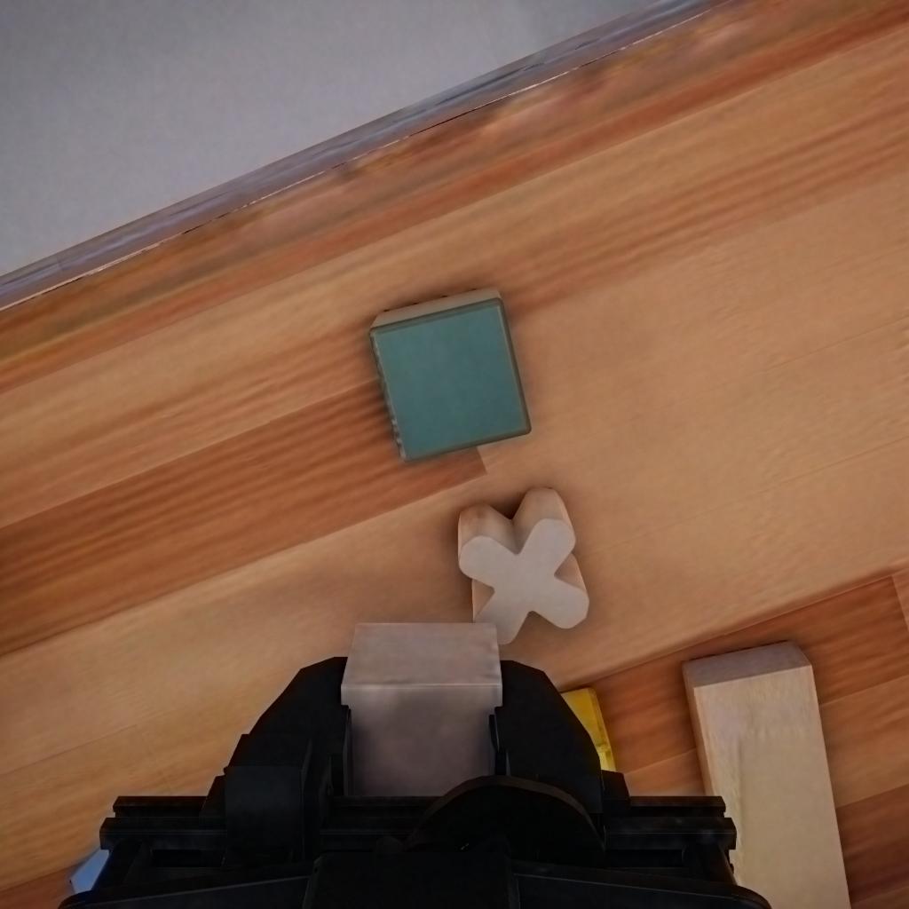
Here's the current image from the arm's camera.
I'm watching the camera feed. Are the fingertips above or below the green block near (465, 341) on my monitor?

below

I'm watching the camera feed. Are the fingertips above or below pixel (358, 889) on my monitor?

above

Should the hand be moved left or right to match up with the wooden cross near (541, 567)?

right

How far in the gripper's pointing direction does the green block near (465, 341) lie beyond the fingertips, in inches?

0.8

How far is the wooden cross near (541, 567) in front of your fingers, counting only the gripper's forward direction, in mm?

24

